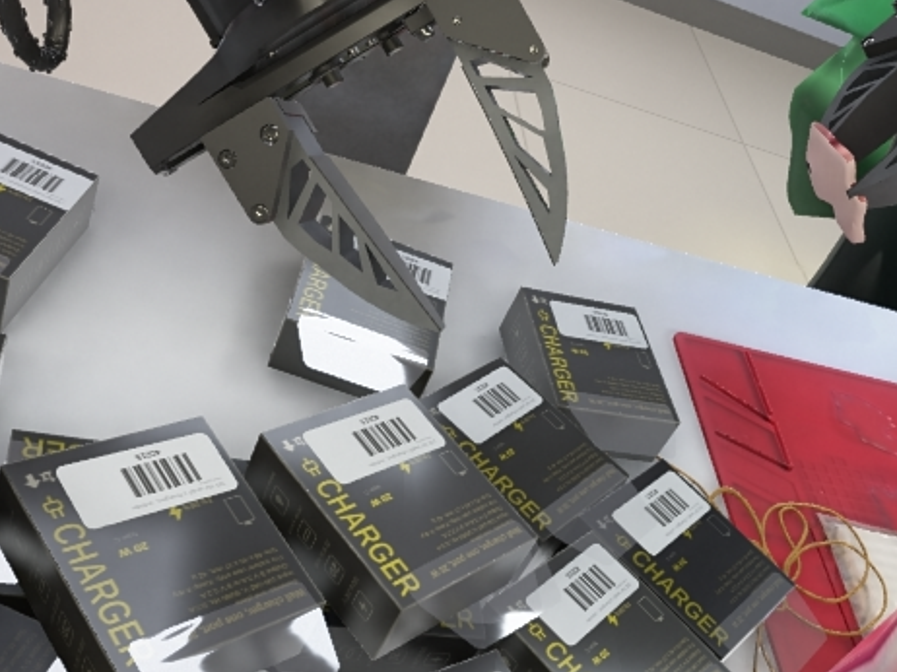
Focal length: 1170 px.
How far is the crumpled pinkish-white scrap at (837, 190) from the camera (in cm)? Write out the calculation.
Actual size ≈ 5.4 cm
Opposite edges: (818, 122), (853, 242)
Size in the image = sqrt((853 - 818)^2 + (242 - 122)^2) = 125 px
Distance from the camera = focal length * actual size / size in the image = 1170 * 5.4 / 125 = 50.5 cm
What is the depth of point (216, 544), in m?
0.400
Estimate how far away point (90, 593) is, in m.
0.367
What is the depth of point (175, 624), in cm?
37.2
